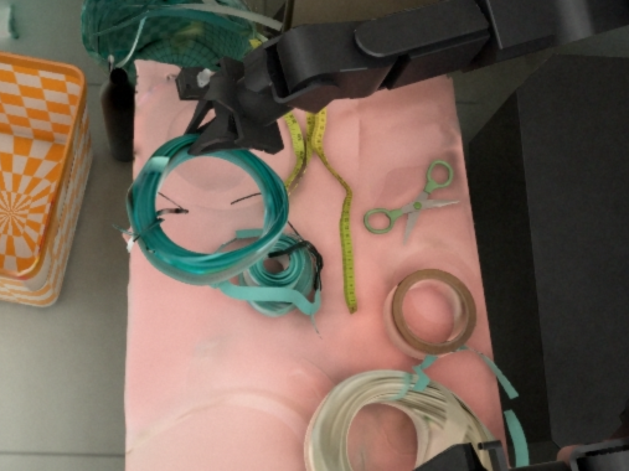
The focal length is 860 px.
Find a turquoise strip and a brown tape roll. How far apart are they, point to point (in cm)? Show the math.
Turquoise strip: pixel (263, 293), depth ≈ 98.2 cm
Brown tape roll: pixel (459, 306), depth ≈ 103.8 cm
Difference in the image plane ≈ 24.0 cm
Depth difference = 103.8 − 98.2 = 5.6 cm
Distance = √(difference in the image plane² + depth difference²) = √(24.0² + 5.6²) = 24.6 cm
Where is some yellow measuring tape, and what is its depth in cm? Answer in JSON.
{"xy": [319, 129], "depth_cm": 112.2}
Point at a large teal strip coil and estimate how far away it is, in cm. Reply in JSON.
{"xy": [194, 274], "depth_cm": 88.4}
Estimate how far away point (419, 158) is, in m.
1.133
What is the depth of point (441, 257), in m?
1.088
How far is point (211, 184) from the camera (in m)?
1.100
